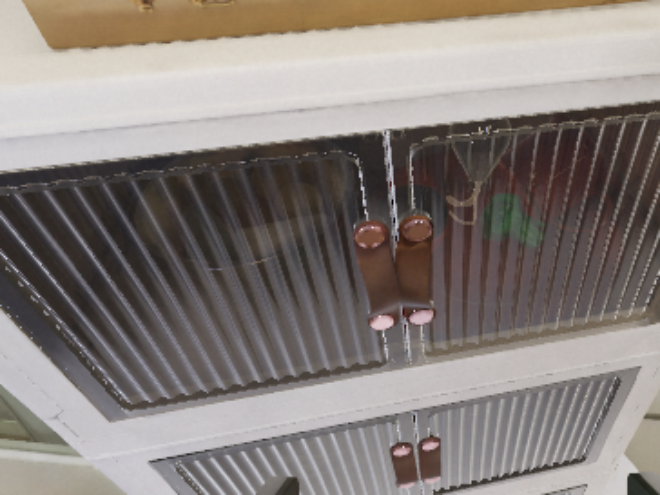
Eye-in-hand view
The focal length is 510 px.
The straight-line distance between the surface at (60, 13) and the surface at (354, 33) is 12 centimetres.
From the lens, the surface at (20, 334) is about 32 centimetres away.
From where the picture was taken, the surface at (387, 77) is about 20 centimetres away.
